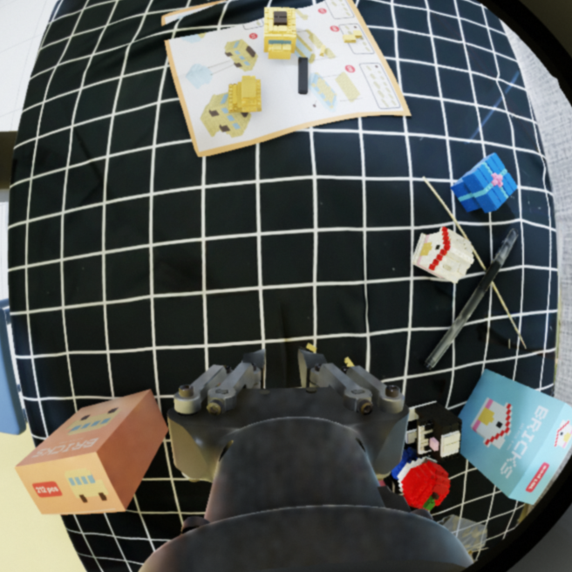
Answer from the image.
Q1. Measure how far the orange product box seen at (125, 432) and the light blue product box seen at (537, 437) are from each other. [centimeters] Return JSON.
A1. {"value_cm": 28.8}

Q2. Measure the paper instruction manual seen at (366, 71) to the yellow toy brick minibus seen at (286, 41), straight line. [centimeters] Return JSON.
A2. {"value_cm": 7.8}

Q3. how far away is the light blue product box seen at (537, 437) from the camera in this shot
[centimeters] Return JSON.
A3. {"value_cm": 17.7}

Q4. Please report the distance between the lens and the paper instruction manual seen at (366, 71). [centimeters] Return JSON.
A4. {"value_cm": 25.8}

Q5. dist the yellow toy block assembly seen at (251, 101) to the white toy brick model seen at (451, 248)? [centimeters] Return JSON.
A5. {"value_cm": 19.0}

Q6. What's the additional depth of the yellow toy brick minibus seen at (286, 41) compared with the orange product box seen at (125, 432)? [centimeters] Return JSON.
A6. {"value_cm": 4.4}

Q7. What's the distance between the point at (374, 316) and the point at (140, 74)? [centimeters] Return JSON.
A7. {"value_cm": 30.0}

